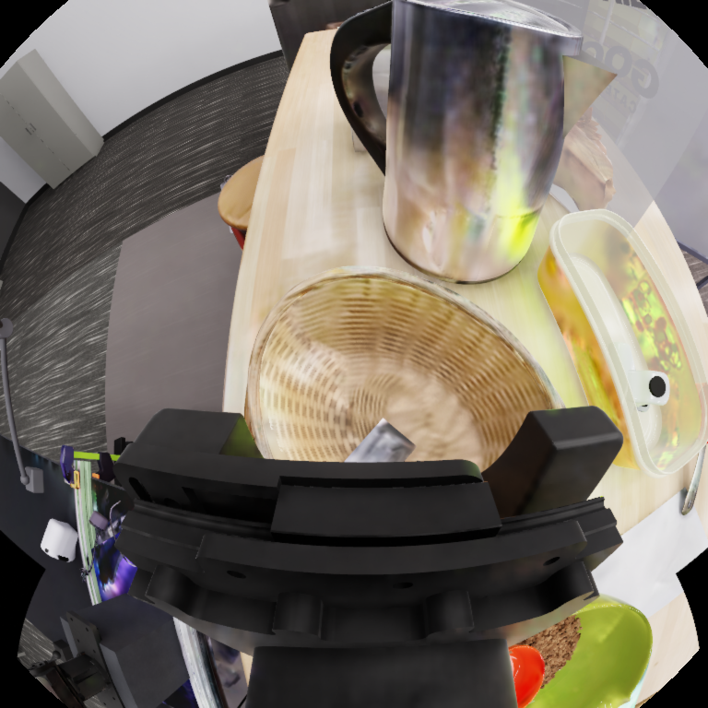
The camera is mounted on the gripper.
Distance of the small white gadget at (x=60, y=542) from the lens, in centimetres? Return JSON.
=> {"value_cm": 35.1}
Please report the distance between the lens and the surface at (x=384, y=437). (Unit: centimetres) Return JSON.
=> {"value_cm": 19.9}
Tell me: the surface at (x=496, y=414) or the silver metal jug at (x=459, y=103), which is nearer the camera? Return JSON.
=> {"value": "silver metal jug at (x=459, y=103)"}
